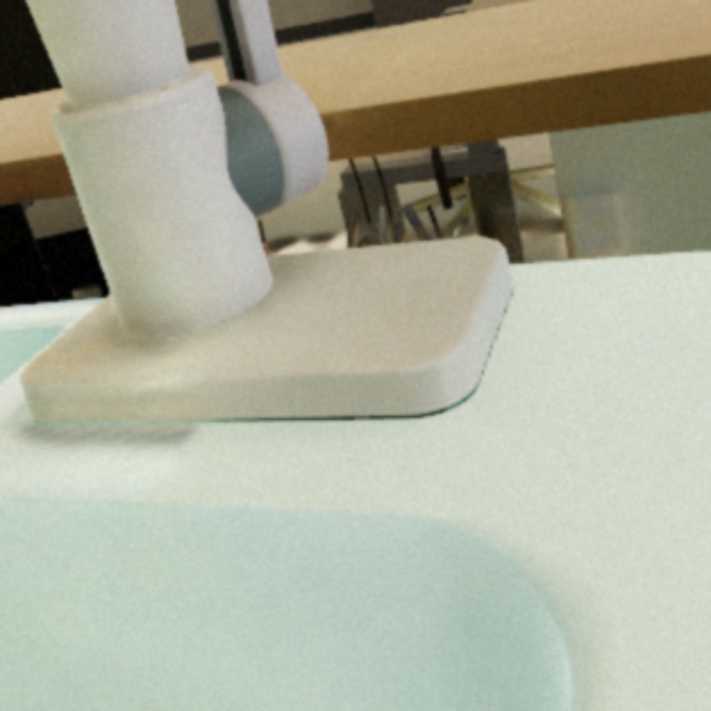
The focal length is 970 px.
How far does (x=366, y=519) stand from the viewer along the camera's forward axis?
0.407 ft

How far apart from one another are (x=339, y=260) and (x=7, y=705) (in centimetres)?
9.6

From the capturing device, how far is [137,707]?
157 millimetres

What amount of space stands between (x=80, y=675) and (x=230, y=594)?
0.037m

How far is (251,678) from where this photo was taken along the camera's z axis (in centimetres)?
14.5

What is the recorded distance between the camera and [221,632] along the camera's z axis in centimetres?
14.3

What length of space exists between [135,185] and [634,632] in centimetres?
10.0

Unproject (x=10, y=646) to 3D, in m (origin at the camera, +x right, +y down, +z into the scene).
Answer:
(-0.056, 0.047, 0.162)

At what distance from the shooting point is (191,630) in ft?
0.475

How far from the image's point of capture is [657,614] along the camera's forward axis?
98mm

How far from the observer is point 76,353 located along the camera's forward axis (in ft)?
0.554

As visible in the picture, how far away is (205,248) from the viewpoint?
16.0 cm

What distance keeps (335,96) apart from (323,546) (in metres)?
0.194

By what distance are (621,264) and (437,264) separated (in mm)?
32

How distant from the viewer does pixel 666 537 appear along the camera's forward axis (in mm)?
108

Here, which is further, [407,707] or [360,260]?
[360,260]

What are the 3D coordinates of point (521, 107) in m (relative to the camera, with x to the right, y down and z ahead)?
(0.045, -0.067, 0.257)

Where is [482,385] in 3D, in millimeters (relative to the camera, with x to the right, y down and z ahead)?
(19, 4, 144)

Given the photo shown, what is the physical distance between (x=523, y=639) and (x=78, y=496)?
2.60 inches
